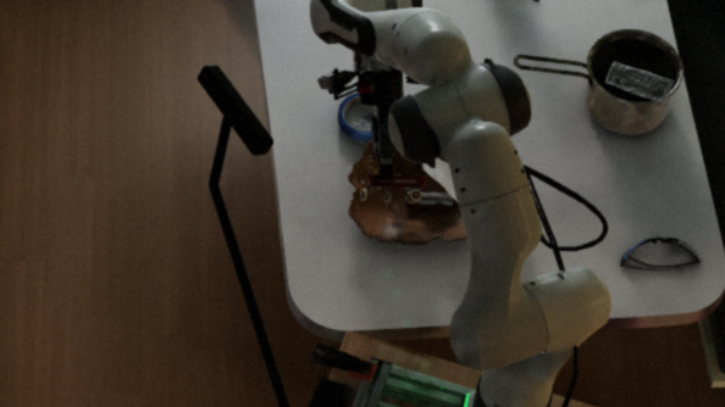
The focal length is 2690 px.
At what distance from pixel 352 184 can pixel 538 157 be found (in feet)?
1.153

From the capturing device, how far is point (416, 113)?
401.0 cm

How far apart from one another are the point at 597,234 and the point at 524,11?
19.88 inches

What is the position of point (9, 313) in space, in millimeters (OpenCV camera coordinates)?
(-697, 218, 5300)

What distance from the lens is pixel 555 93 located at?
4785 millimetres

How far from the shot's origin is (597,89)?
4.688 metres

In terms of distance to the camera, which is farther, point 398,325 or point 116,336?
point 116,336

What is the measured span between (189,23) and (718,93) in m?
1.260

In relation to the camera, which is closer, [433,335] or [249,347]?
[433,335]

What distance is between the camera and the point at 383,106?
4456 millimetres

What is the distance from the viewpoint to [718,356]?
15.708 feet

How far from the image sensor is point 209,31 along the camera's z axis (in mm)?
5762

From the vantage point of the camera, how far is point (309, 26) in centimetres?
483.4

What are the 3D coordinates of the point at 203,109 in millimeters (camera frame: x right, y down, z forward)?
(-334, -198, 5636)

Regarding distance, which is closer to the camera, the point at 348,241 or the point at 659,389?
the point at 348,241

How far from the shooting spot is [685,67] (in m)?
5.118

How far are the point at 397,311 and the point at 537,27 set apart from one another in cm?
68.4

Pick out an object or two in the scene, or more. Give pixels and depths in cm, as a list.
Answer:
- blue round ring (346, 104): 470.2 cm
- silver metal pot (632, 115): 468.7 cm
- sunglasses (675, 241): 459.1 cm
